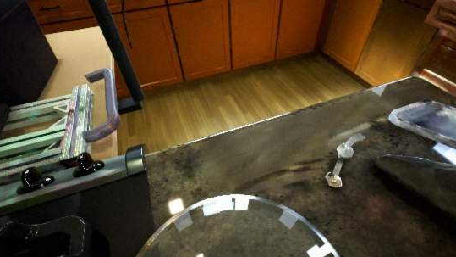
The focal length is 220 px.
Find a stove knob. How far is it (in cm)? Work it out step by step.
Position in the image: (84, 160)
Endpoints: (81, 152), (90, 173)
Span in pixels = √((90 - 81)² + (173 - 152)²) = 23 px
True span ≈ 3.6 cm
Distance = focal length × true span / span in pixels = 220 × 3.6 / 23 = 34.4 cm
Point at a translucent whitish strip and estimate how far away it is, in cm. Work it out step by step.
Position in the image: (342, 152)
Endpoints: (329, 185), (356, 134)
Span in pixels = √((356 - 329)² + (185 - 134)²) = 58 px
True span ≈ 7.4 cm
Distance = focal length × true span / span in pixels = 220 × 7.4 / 58 = 28.1 cm
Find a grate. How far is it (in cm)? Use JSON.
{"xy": [7, 240], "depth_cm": 21.2}
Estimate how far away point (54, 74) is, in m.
0.706
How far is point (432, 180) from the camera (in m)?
0.265
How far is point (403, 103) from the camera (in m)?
0.399
